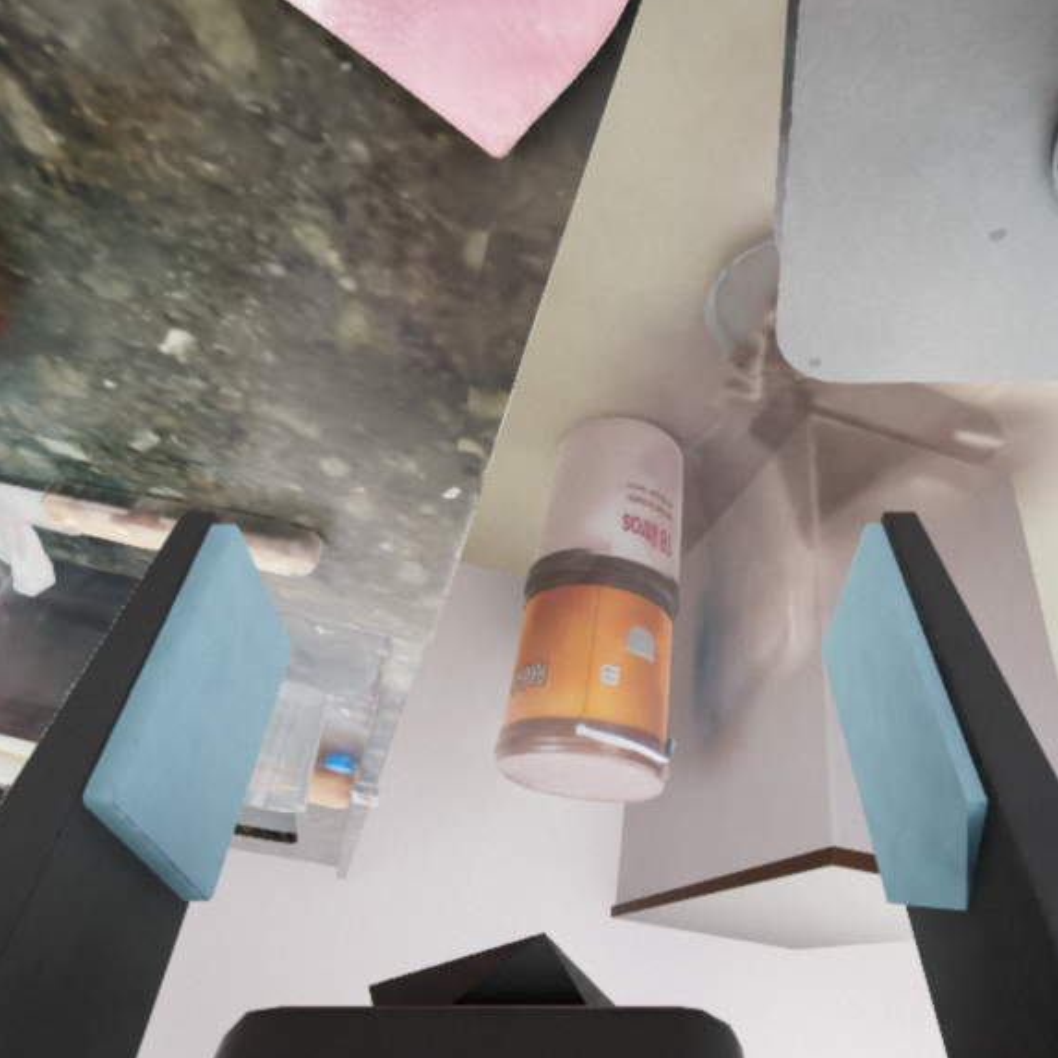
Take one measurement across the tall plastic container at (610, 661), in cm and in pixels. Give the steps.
Actual size ~ 26.3 cm
Endpoints: (519, 645), (669, 672)
Apparent size = sqrt((669 - 519)**2 + (672 - 645)**2) = 152 px
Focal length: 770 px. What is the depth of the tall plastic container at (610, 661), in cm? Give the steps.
Distance from the camera = focal length * actual size / apparent size = 770 * 26.3 / 152 = 133.2 cm
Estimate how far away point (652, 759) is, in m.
1.199
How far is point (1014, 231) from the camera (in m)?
0.640
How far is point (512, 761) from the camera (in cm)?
124.0
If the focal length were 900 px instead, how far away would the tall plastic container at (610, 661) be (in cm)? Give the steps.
Distance from the camera = focal length * actual size / apparent size = 900 * 26.3 / 152 = 155.7 cm
